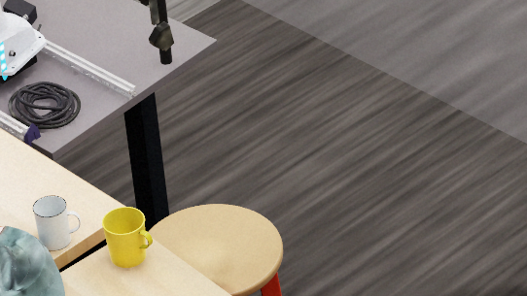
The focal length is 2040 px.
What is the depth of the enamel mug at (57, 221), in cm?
442.0
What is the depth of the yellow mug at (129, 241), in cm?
431.4
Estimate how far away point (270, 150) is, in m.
6.283
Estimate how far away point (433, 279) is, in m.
5.723
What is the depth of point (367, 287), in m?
5.726
